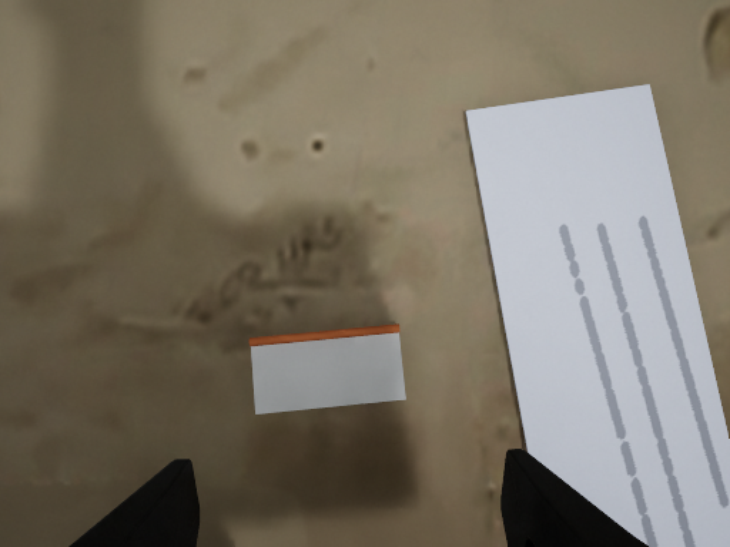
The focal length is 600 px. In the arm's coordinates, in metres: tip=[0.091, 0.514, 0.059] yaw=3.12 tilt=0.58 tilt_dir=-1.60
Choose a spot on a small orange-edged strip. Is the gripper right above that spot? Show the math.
Small orange-edged strip: pixel (291, 386)
Going straight down, the gripper lands at: (350, 442)
Gap right in the picture ~ -0.015 m
Gap up in the picture ~ 0.016 m
Picture right, in the arm's axes = (cos(yaw), sin(yaw)) = (cos(3.12), sin(3.12)) = (-1.000, 0.022)
Picture up, in the arm's axes = (-sin(yaw), cos(yaw)) = (-0.022, -1.000)
Move = gap right * picture right + gap up * picture up = -0.015 * (-1.000, 0.022) + 0.016 * (-0.022, -1.000) = (0.015, -0.016) m
Goal = tip + move = (0.091, 0.514) + (0.015, -0.016) = (0.106, 0.498) m
Length of the move = sqrt(0.015**2 + (-0.016)**2) = 0.022 m
Lined up (within 0.02 m)? 0.022 >= 0.02, so no
